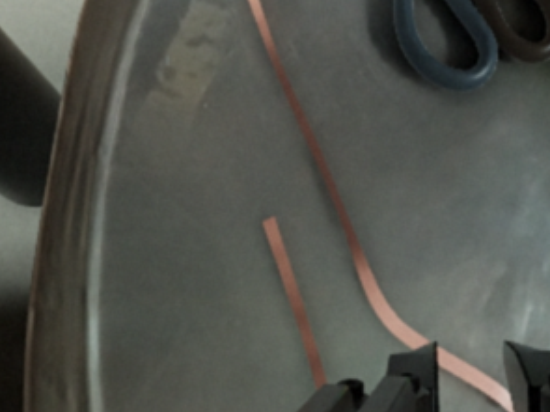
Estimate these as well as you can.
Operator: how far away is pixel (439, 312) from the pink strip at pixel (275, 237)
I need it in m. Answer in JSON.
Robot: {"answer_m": 0.079}
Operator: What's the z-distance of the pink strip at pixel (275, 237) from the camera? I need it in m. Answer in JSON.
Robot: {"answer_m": 0.318}
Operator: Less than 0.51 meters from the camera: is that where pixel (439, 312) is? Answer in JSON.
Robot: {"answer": true}
